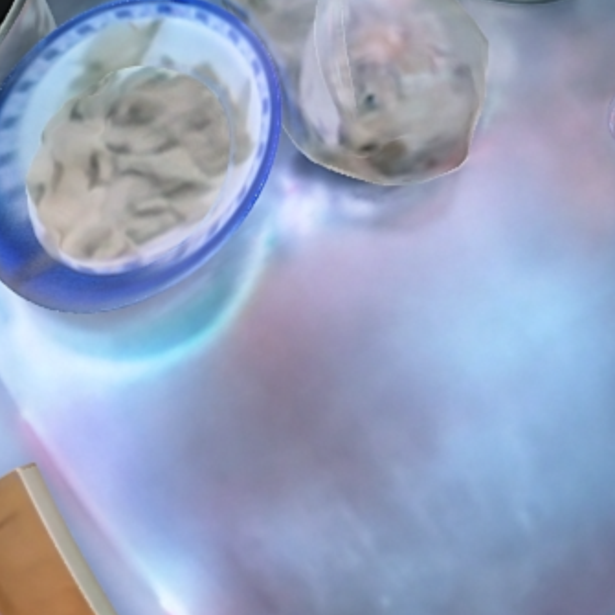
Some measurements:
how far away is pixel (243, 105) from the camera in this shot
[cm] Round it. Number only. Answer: 27
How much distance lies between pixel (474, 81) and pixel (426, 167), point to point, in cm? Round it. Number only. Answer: 5
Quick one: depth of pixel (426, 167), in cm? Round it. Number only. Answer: 25
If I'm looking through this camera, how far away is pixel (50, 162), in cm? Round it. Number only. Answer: 26
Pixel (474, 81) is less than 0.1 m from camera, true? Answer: no
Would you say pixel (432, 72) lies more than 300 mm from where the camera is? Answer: no
